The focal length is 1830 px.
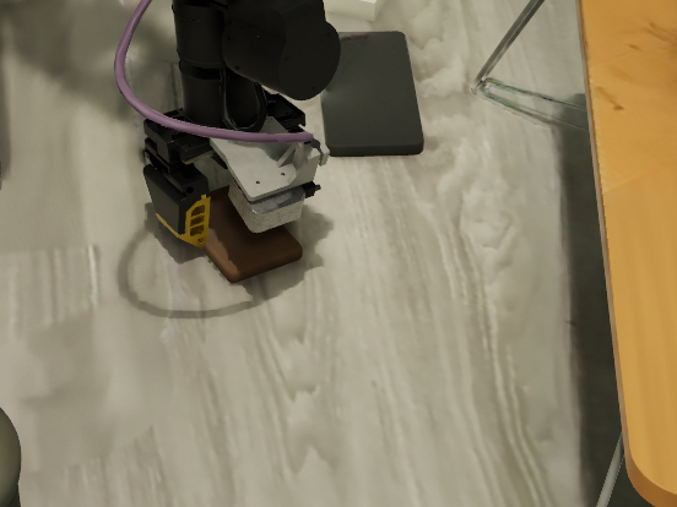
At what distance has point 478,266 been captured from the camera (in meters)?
1.360

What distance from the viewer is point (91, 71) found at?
1.544m

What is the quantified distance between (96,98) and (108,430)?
0.380 metres

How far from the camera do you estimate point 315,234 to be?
1.386m

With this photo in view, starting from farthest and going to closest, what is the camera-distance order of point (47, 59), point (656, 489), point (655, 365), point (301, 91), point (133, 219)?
point (47, 59) → point (133, 219) → point (301, 91) → point (655, 365) → point (656, 489)

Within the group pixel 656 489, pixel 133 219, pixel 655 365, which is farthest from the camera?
pixel 133 219

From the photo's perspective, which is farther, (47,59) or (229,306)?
(47,59)

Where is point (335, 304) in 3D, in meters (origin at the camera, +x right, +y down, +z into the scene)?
(-0.002, 0.037, 1.327)

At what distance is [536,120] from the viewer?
1498mm

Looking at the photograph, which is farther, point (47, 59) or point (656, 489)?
point (47, 59)

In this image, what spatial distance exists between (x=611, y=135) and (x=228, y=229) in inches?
14.64

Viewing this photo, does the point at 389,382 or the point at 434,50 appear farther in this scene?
the point at 434,50

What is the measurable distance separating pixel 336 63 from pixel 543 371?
259 millimetres

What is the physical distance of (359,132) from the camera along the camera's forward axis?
1.463 meters

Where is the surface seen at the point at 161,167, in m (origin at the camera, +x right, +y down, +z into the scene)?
(-0.130, -0.063, 1.341)

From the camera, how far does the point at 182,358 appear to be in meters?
1.283

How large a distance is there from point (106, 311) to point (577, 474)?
14.16 inches

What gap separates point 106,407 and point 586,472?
32.7 cm

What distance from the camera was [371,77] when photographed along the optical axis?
1521mm

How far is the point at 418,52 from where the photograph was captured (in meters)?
1.571

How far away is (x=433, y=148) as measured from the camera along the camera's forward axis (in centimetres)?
146.8

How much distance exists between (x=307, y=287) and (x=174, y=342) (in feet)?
0.362

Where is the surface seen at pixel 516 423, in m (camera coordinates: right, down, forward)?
(0.121, 0.115, 1.238)
